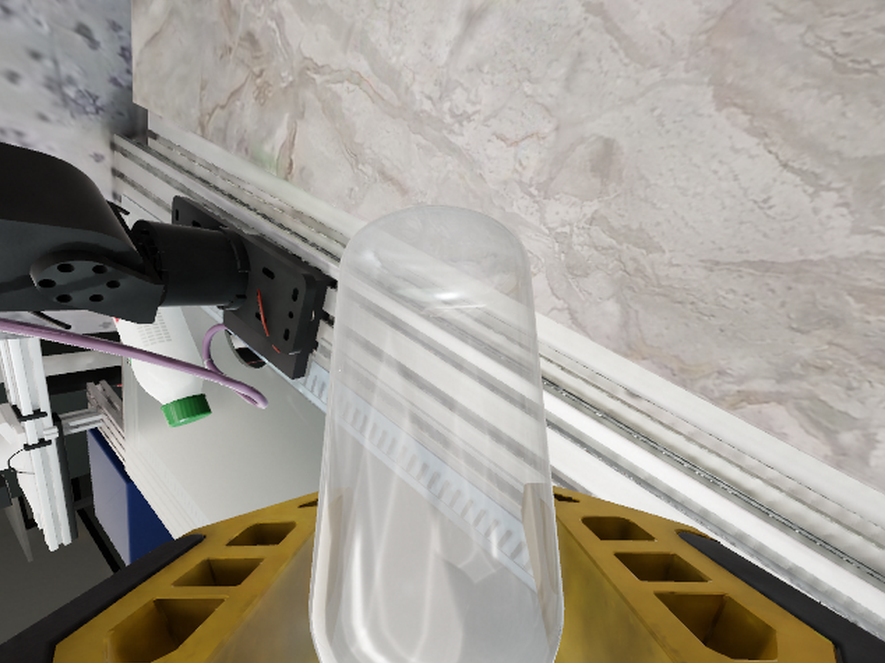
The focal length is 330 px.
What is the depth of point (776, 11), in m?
0.12
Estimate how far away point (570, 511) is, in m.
0.07
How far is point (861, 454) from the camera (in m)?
0.14
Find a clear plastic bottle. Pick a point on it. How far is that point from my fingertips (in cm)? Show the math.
Where the fingertips would meet: pixel (437, 508), depth ≈ 9.3 cm
Clear plastic bottle: pixel (427, 472), depth ≈ 5.3 cm
Ahead = object depth - fingertip depth = 5.3 - 9.3 = -4.0 cm
Right of the fingertips ≈ -0.2 cm
Down from the fingertips ≈ -2.2 cm
Distance = √(ahead² + right² + down²) = √((-4.0)² + (-0.2)² + (-2.2)²) = 4.6 cm
